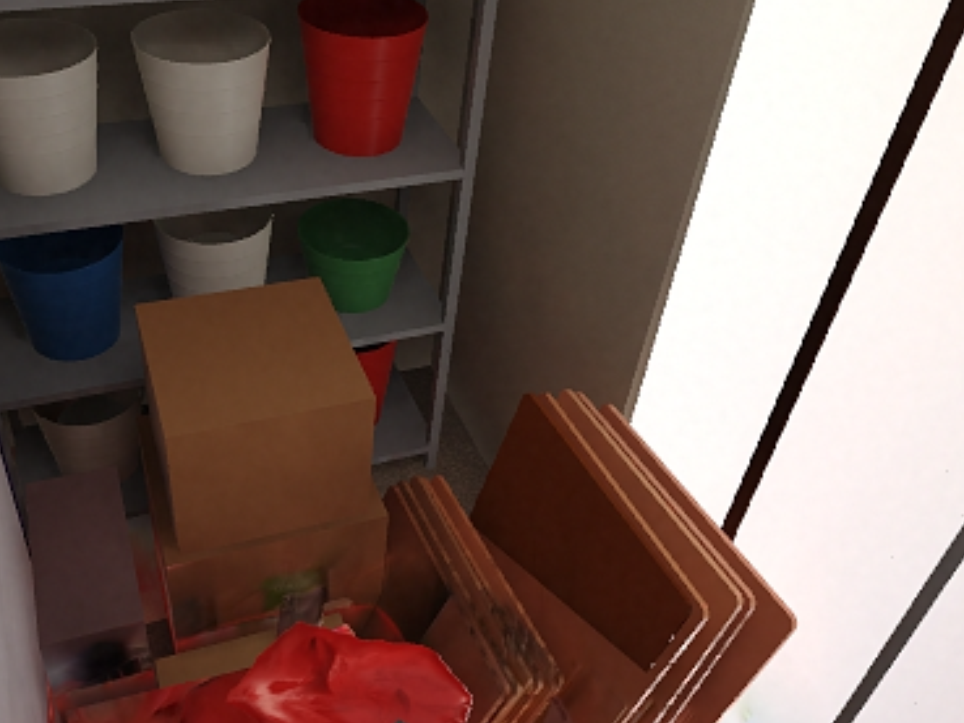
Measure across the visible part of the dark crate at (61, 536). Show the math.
Real size ~ 19.2 cm
Edge pixels: (36, 611), (138, 593)
Size in pixels = sqrt((138 - 36)**2 + (611 - 593)**2) = 104 px
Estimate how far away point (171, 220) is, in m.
2.470
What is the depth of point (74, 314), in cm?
229.1
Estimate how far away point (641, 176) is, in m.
1.951
